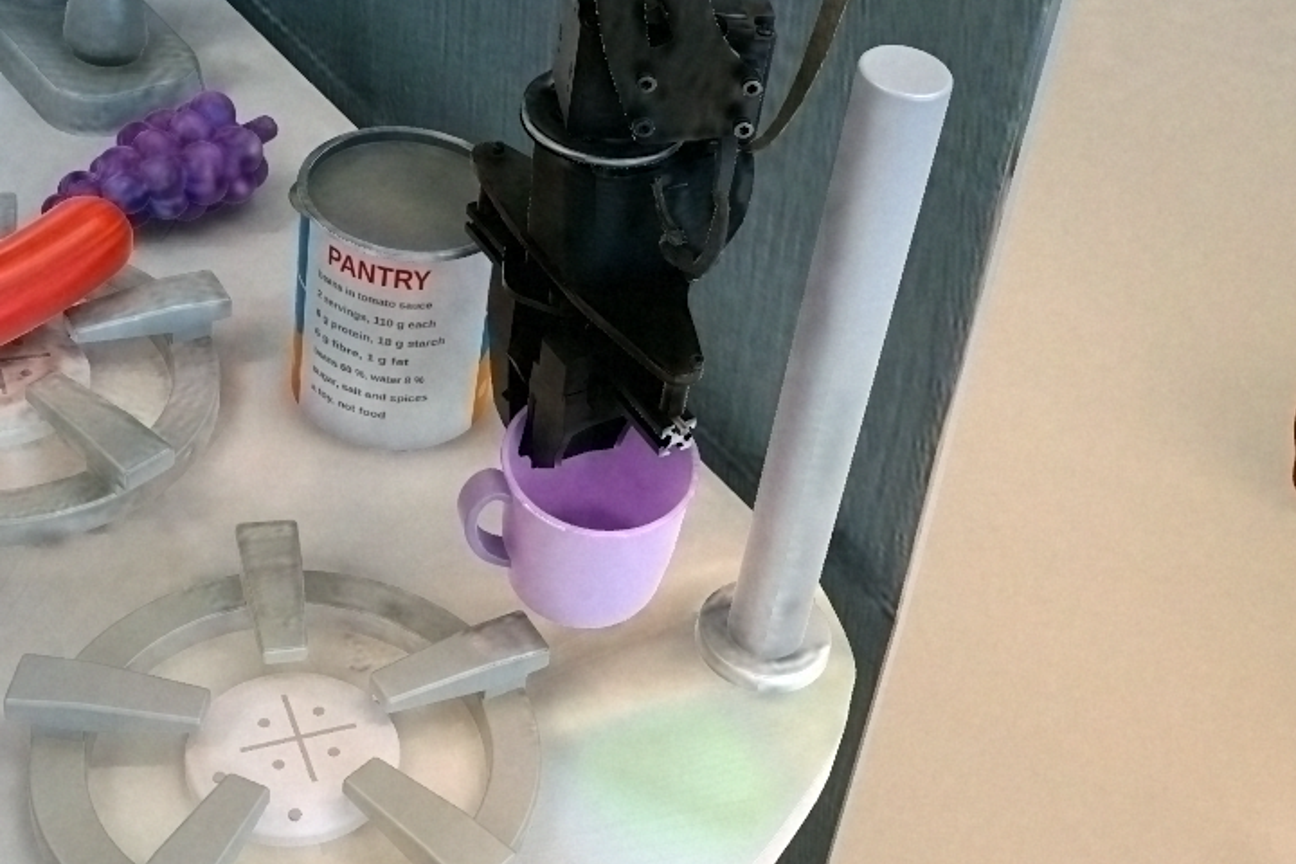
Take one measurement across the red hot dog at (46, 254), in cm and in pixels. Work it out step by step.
Physical span ≈ 2.6 cm
Edges: (28, 225), (76, 302)
Span in the image = √((76 - 28)² + (302 - 225)²) = 91 px
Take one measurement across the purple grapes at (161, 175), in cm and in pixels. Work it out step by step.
Physical span ≈ 3.5 cm
Edges: (140, 120), (179, 219)
Span in the image = √((179 - 140)² + (219 - 120)²) = 106 px
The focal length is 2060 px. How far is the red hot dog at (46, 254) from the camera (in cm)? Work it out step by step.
Distance = focal length × physical span / span in the image = 2060 × 2.6 / 91 = 58.9 cm
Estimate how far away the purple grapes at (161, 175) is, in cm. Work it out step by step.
Distance = focal length × physical span / span in the image = 2060 × 3.5 / 106 = 68.0 cm
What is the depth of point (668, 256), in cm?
49.7
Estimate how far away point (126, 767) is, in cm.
53.6
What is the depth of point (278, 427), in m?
0.642
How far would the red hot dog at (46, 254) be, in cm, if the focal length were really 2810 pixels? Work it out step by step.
Distance = focal length × physical span / span in the image = 2810 × 2.6 / 91 = 80.3 cm
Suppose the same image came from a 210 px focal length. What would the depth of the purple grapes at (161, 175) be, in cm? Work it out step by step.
Distance = focal length × physical span / span in the image = 210 × 3.5 / 106 = 6.9 cm
